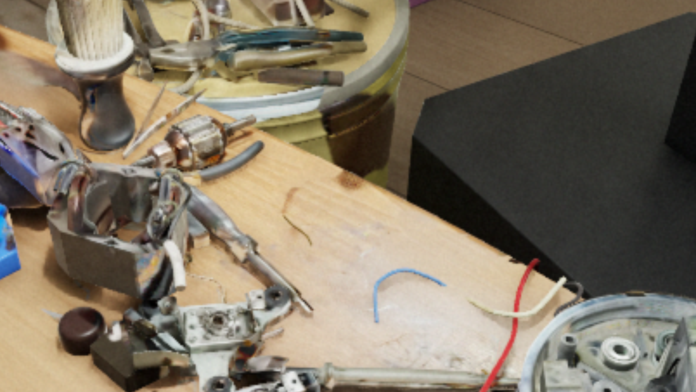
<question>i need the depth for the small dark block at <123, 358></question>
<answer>Depth: 0.536 meters.</answer>
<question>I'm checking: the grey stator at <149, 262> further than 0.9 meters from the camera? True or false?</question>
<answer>false</answer>
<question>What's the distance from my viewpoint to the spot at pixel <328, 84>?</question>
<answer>I'd say 0.932 meters.</answer>
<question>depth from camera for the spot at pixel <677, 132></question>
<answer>About 1.215 meters from the camera.</answer>
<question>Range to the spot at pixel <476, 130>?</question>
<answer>It's roughly 1.251 meters from the lens.</answer>
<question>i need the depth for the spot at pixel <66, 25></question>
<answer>Depth: 0.644 meters.</answer>
